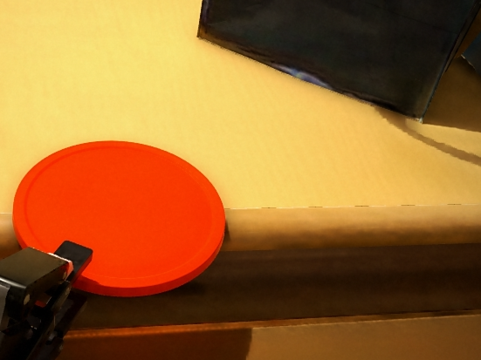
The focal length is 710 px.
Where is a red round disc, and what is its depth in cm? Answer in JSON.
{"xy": [89, 187], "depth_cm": 53.8}
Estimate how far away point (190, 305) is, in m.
0.613
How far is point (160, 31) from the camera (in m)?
0.747
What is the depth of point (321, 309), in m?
0.651
